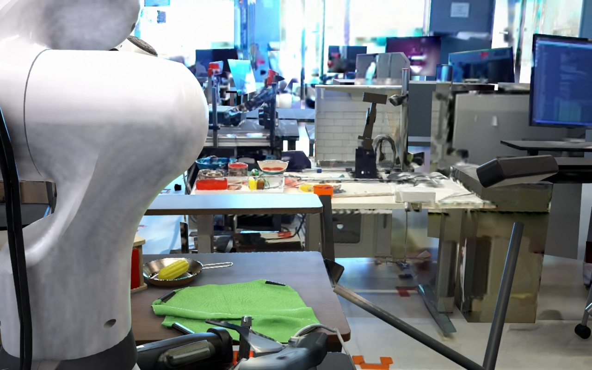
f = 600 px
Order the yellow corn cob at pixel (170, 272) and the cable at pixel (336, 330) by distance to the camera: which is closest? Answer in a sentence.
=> The nearer one is the cable.
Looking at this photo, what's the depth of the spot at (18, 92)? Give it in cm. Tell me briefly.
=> Roughly 44.6 cm.
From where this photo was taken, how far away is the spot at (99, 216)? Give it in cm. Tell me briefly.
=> Roughly 46.9 cm from the viewpoint.
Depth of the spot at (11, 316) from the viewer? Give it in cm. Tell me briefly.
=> 48.7 cm from the camera.
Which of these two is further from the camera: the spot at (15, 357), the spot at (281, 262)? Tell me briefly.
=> the spot at (281, 262)
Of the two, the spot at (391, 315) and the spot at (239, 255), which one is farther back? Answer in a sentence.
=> That's the spot at (239, 255).
